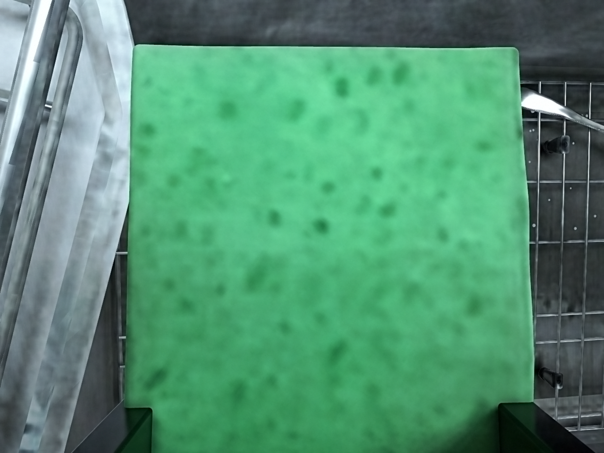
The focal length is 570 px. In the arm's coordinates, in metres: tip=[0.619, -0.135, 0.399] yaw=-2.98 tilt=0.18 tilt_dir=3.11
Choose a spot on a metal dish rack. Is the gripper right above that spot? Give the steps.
Metal dish rack: pixel (20, 108)
Spot straight below the gripper: (225, 240)
Error right in the image ≈ -0.071 m
Error up in the image ≈ 0.071 m
Image right, in the arm's axes = (cos(yaw), sin(yaw)) = (cos(-2.98), sin(-2.98)) = (-0.987, -0.161)
Image up, in the arm's axes = (-sin(yaw), cos(yaw)) = (0.161, -0.987)
Move = error right * image right + error up * image up = -0.071 * (-0.987, -0.161) + 0.071 * (0.161, -0.987) = (0.082, -0.059) m
New position = tip + move = (0.619, -0.135) + (0.082, -0.059) = (0.701, -0.194) m
Distance to move = sqrt(0.082^2 + (-0.059)^2) = 0.101 m
Lined up (within 0.02 m)? 0.101 >= 0.02, so no
